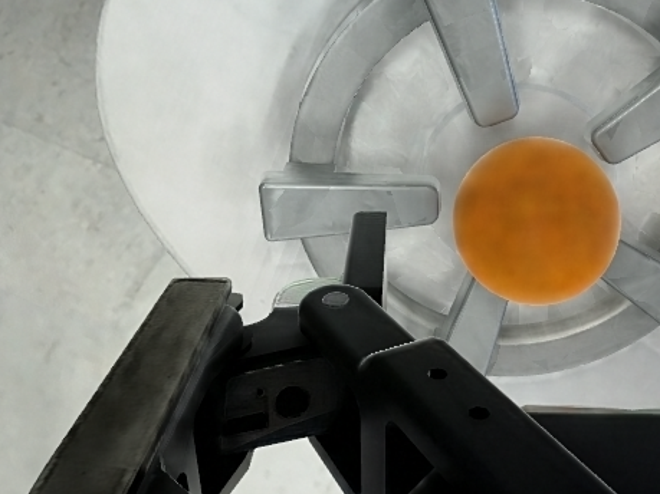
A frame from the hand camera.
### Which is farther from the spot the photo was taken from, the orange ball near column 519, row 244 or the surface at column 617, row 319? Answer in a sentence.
From the camera's viewpoint, the farther of the orange ball near column 519, row 244 and the surface at column 617, row 319 is the surface at column 617, row 319.

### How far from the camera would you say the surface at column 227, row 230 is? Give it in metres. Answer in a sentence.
Along the camera's viewing axis, the surface at column 227, row 230 is 0.238 metres out.

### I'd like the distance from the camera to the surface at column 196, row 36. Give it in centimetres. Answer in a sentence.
In camera coordinates, the surface at column 196, row 36 has a depth of 21.3 centimetres.

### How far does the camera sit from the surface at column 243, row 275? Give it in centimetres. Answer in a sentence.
The surface at column 243, row 275 has a depth from the camera of 24.4 centimetres.

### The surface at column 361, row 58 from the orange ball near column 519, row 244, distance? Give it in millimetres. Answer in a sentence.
The surface at column 361, row 58 and the orange ball near column 519, row 244 sit about 67 millimetres from each other.

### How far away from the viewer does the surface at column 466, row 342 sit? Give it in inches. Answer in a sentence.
From where the picture was taken, the surface at column 466, row 342 is about 8.6 inches away.

